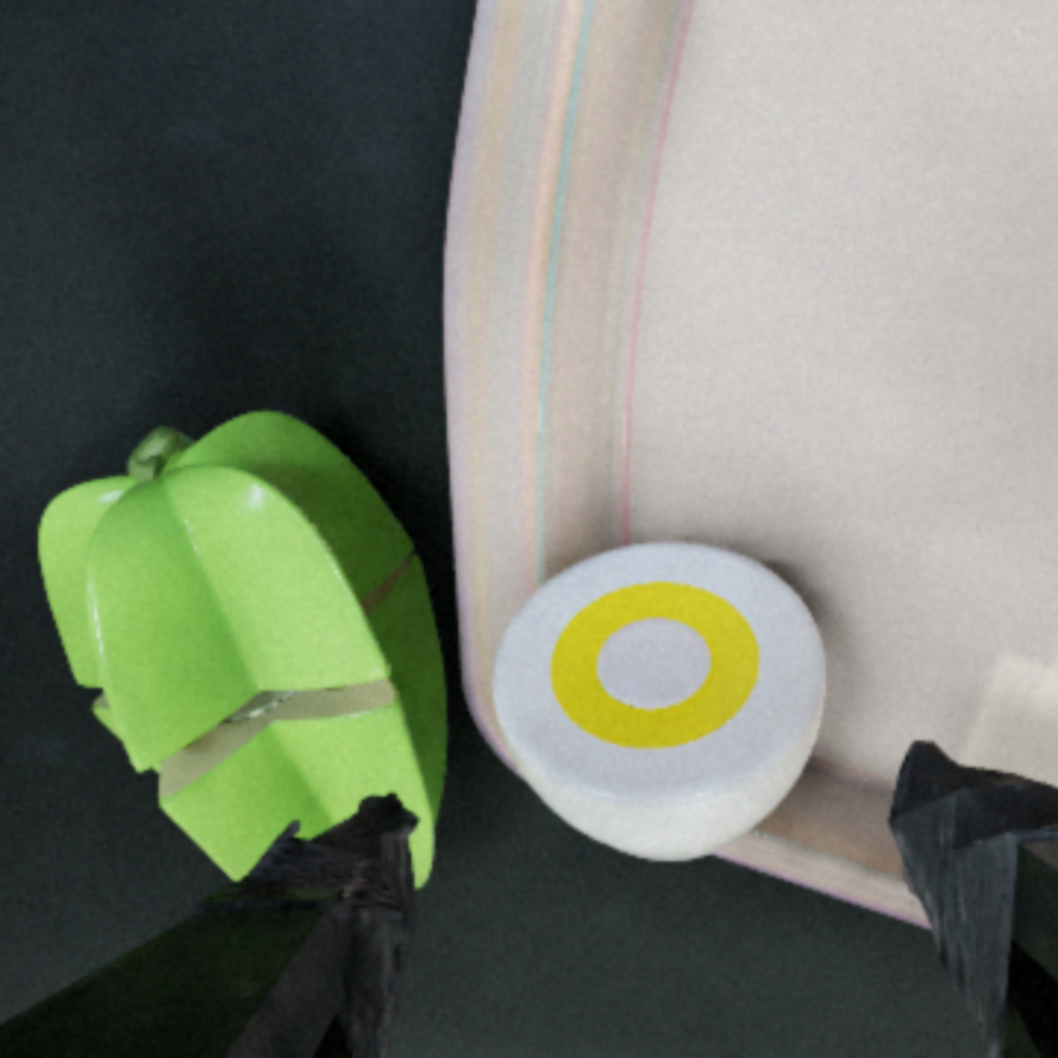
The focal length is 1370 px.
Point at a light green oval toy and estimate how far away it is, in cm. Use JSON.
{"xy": [268, 498], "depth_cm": 15.9}
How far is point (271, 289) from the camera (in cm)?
18.5
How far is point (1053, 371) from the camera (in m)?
0.15
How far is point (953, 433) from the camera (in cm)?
15.7
